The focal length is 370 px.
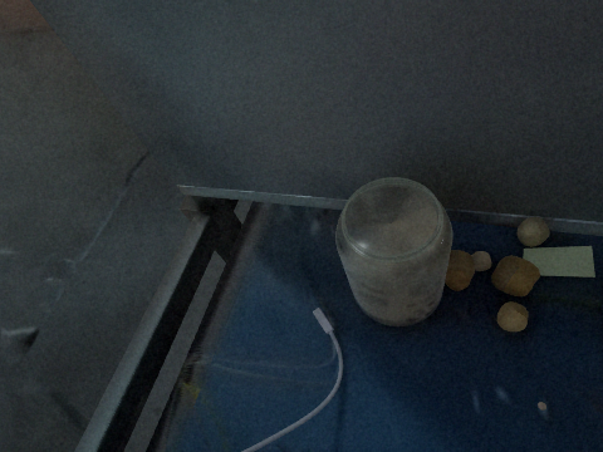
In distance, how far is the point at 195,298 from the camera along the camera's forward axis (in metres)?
1.378

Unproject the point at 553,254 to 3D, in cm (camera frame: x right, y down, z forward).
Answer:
(23.1, 2.6, 33.4)

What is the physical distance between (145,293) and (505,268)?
1.388 m

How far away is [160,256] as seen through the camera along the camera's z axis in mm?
1528

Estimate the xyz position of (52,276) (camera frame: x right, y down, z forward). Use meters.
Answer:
(-1.051, 0.215, 1.611)

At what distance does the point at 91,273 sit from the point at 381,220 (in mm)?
1607

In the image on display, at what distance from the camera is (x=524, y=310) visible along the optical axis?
295 millimetres

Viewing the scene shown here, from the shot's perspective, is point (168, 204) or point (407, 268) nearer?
point (407, 268)

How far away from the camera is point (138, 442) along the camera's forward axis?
44.96 inches

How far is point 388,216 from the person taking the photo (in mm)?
271

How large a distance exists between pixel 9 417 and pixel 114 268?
587mm

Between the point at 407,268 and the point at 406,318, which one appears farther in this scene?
the point at 406,318

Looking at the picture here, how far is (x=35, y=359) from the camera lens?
4.590 feet

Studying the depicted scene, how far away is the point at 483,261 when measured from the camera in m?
0.333

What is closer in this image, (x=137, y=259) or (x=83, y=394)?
(x=83, y=394)

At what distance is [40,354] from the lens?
140.6cm

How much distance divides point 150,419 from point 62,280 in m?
0.767

